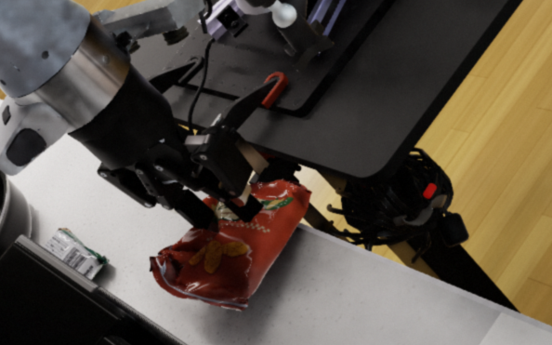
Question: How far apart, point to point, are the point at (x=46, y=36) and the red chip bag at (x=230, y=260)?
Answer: about 24.2 cm

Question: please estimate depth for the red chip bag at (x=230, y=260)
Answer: about 94.5 cm

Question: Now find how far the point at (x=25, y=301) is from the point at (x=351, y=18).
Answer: about 77.8 cm

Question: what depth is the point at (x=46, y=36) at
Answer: about 82.5 cm

